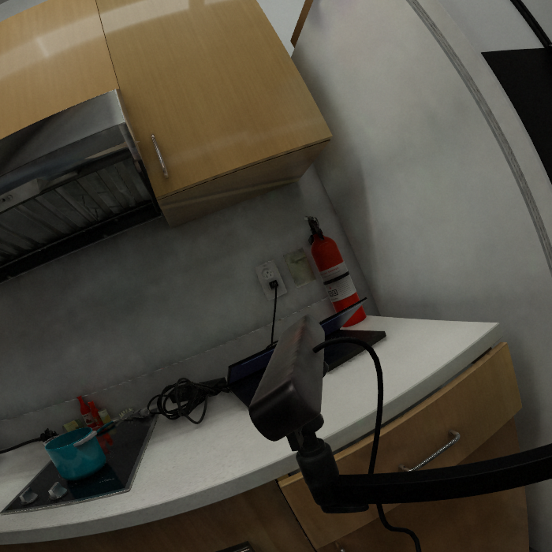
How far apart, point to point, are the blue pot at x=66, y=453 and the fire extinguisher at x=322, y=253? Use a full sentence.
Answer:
The real-world distance between the blue pot at x=66, y=453 and the fire extinguisher at x=322, y=253 is approximately 850 millimeters.
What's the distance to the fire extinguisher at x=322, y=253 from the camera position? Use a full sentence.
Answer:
The fire extinguisher at x=322, y=253 has a depth from the camera of 1060 millimeters.
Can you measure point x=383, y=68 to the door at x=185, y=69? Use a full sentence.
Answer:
In the real scene, point x=383, y=68 and the door at x=185, y=69 are separated by 478 millimeters, point to point.
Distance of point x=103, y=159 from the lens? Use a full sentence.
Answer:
Seen from the camera, point x=103, y=159 lies at a depth of 640 millimeters.
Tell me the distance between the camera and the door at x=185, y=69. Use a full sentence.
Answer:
In camera coordinates, the door at x=185, y=69 has a depth of 755 millimeters.
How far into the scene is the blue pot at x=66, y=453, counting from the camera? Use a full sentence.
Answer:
Measured from the camera, the blue pot at x=66, y=453 is 545 millimeters away.
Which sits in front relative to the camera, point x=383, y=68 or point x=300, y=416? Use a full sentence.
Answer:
Comparing point x=383, y=68 with point x=300, y=416, the nearer to the camera is point x=300, y=416.
